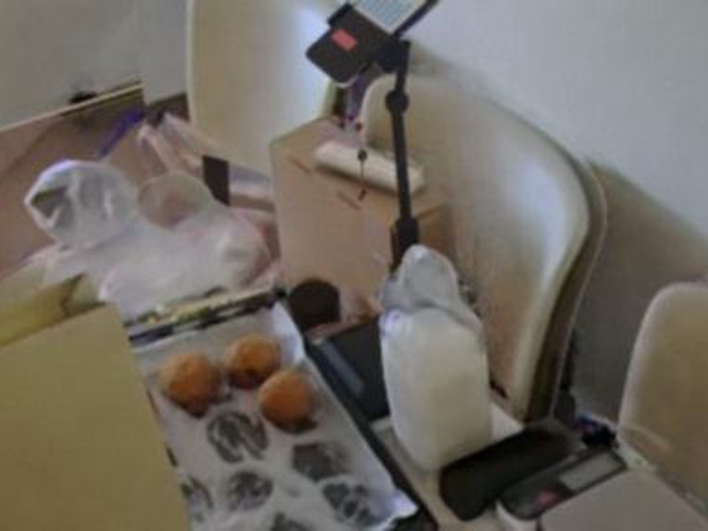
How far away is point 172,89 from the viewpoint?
2.074 m

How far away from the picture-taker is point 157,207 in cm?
158.9

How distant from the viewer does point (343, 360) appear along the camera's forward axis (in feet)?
4.305

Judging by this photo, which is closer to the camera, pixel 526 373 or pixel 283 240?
pixel 526 373

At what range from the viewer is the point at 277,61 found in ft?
6.367

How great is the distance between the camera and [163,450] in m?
0.952

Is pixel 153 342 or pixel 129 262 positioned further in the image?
pixel 129 262

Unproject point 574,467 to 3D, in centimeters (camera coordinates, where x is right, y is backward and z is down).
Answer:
(19.1, -116.7, 17.5)

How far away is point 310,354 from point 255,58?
2.535 feet

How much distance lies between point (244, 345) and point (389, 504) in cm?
24.3

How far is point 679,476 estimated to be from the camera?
4.317 ft

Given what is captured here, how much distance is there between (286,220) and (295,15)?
38.2 centimetres

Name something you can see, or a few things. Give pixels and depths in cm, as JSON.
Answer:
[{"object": "phone stand", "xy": [378, 35], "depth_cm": 109.5}, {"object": "white cylinder", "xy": [325, 153], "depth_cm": 155.0}, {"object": "baked mooncake", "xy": [292, 413], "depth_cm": 123.8}, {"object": "white plastic bag", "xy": [417, 373], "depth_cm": 113.1}]

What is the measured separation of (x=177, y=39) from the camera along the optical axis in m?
2.036

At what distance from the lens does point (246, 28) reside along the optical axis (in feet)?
6.481

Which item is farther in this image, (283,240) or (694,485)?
(283,240)

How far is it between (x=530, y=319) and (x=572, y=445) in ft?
0.837

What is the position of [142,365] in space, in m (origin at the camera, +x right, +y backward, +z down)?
(-0.212, -1.343, 0.101)
